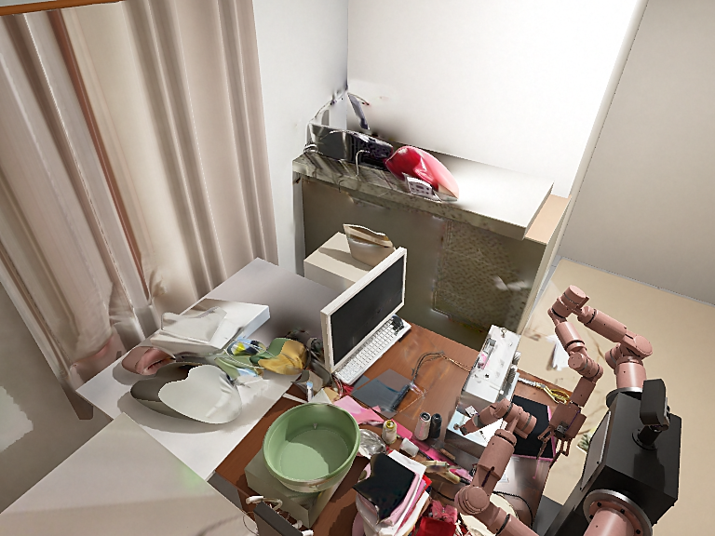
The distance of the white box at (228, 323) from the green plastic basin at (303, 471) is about 0.82 meters.
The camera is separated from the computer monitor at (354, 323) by 1.85 meters.
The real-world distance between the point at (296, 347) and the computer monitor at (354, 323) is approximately 0.33 meters.
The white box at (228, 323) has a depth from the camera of 2.06 meters.
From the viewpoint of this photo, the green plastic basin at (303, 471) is 1.48 meters away.
